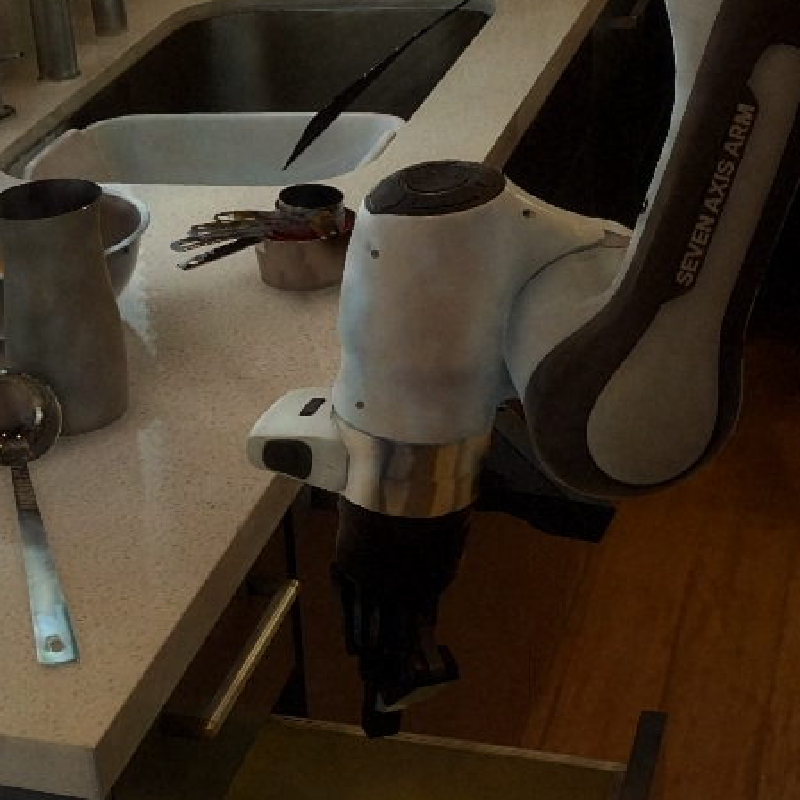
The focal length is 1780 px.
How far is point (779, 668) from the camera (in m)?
2.437
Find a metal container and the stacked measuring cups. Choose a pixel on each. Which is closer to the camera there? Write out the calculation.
Metal container: pixel (68, 350), depth ≈ 120.9 cm
Stacked measuring cups: pixel (309, 259), depth ≈ 139.7 cm
Comparison: 120.9 < 139.7
Closer to the camera: metal container
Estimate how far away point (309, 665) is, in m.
1.328
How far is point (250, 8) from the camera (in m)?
2.270
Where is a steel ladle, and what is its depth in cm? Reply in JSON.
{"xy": [22, 409], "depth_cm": 123.1}
